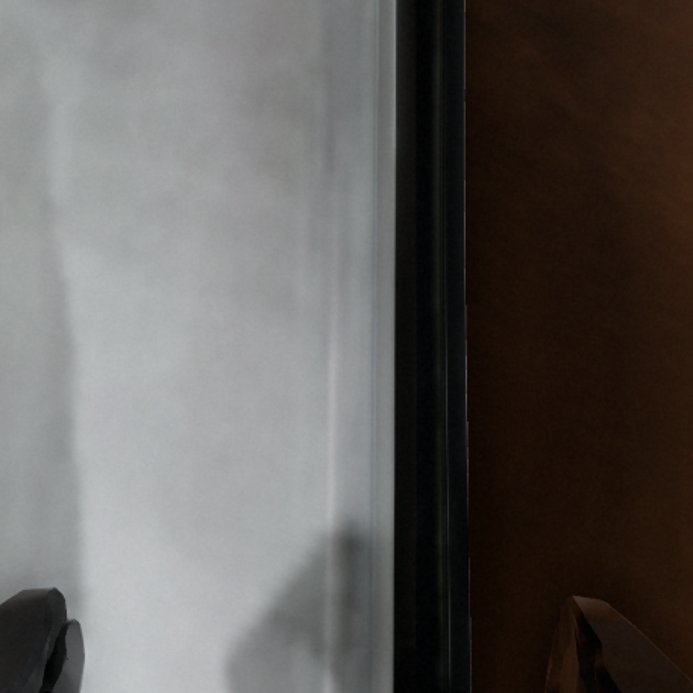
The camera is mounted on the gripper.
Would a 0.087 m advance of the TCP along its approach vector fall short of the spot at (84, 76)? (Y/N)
N

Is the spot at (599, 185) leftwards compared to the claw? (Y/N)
N

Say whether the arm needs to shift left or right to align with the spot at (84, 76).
left

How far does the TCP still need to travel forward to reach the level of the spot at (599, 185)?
about 44 mm

